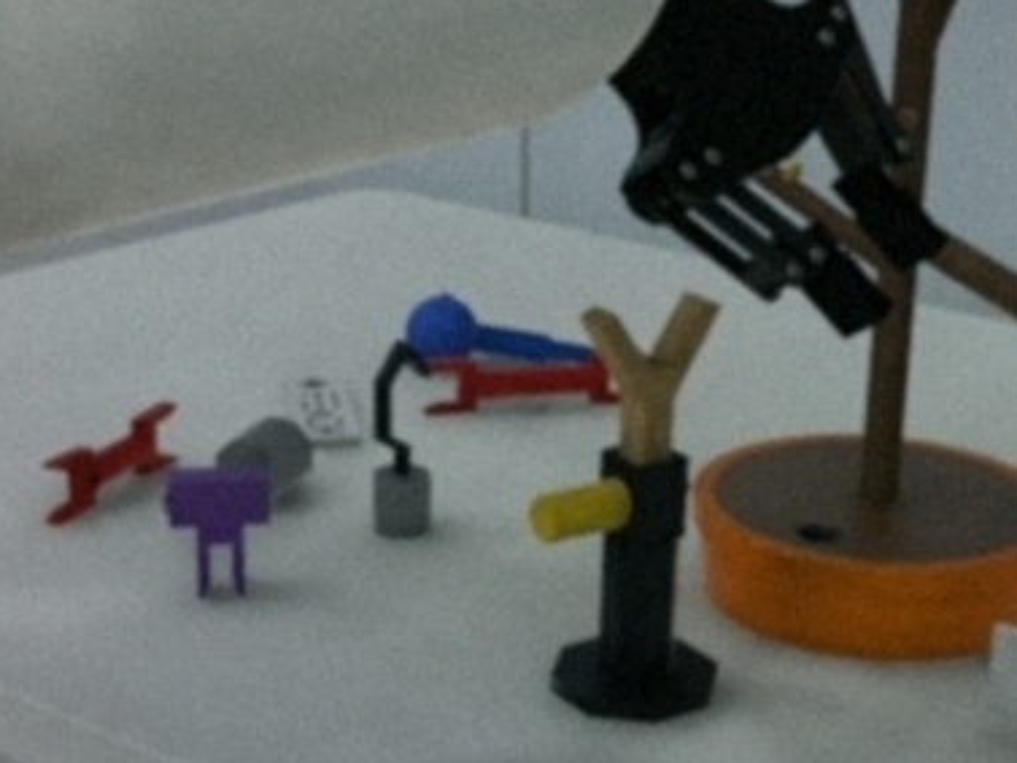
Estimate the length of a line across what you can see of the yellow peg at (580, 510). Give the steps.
Physical size ≈ 3.1 cm
Edges: (528, 522), (628, 500)
Size in the image = √((628 - 528)² + (522 - 500)²) = 102 px
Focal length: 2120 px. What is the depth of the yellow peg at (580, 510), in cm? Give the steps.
Depth = focal length × physical size / size in the image = 2120 × 3.1 / 102 = 64.4 cm
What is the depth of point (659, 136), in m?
0.566
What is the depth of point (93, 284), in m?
1.086
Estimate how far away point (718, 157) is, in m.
0.559
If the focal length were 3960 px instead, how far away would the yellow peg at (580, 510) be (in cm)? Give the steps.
Depth = focal length × physical size / size in the image = 3960 × 3.1 / 102 = 120.4 cm
